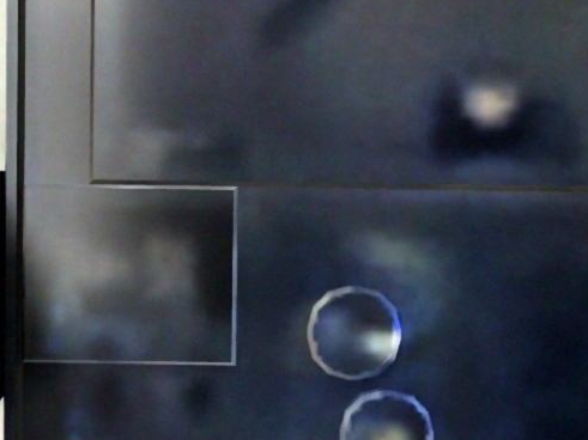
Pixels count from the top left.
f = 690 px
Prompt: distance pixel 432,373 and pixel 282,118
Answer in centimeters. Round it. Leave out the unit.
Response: 3

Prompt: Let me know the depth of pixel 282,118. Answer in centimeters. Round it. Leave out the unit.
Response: 7

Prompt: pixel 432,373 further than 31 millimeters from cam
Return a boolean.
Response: True

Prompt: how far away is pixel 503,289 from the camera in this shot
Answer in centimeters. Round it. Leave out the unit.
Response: 7

